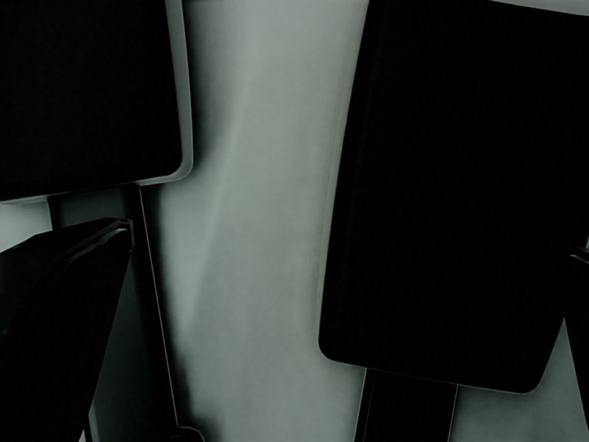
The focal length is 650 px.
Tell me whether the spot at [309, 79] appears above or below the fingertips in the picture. above
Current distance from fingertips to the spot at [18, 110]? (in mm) ~67 mm
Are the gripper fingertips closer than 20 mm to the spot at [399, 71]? no
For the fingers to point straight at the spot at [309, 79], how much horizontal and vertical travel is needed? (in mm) left by 9 mm; up by 10 mm
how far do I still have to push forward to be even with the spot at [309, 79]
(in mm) ~54 mm
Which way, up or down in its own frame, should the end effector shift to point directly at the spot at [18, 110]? up
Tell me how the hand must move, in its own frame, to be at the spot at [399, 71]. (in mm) right by 8 mm; up by 22 mm; forward by 23 mm
